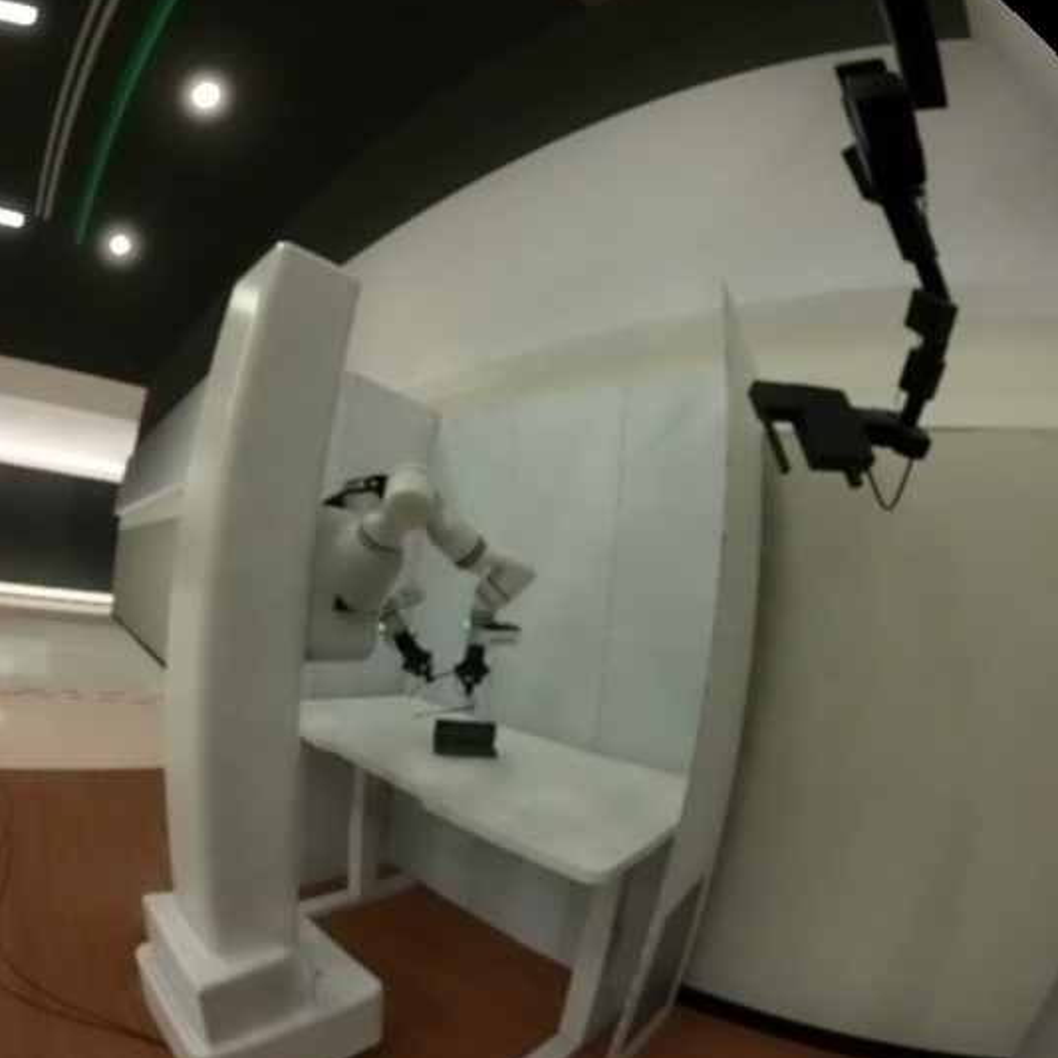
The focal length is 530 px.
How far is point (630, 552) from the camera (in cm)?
139.5
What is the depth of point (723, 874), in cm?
115.9
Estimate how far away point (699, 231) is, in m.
1.21
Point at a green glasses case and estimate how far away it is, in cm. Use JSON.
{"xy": [445, 735], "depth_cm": 132.8}
